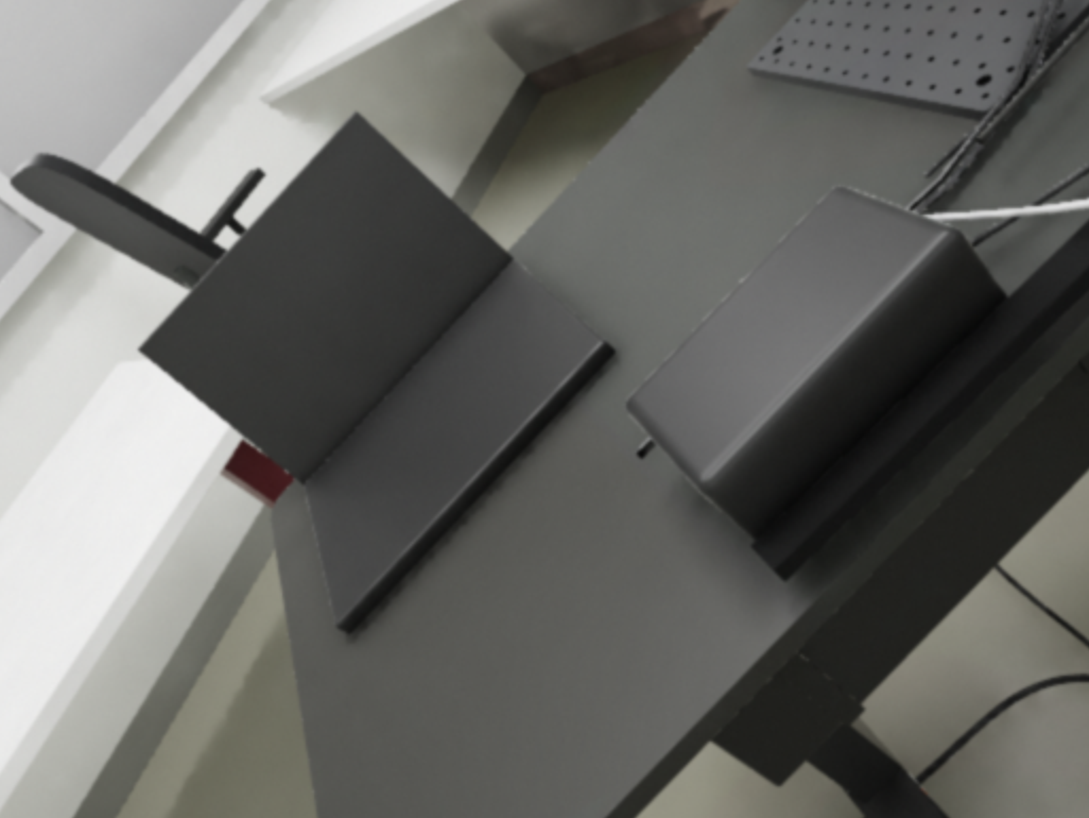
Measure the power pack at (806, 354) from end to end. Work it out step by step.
True size ~ 19.7 cm
Edges: (685, 476), (941, 220)
Size in the image = sqrt((941 - 685)**2 + (476 - 220)**2) = 362 px
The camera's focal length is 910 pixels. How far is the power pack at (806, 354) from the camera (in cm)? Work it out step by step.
Depth = focal length * true size / size in the image = 910 * 19.7 / 362 = 49.5 cm
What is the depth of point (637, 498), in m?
0.655
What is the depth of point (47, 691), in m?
1.099
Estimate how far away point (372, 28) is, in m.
2.192
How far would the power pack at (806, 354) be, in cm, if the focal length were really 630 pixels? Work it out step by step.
Depth = focal length * true size / size in the image = 630 * 19.7 / 362 = 34.3 cm
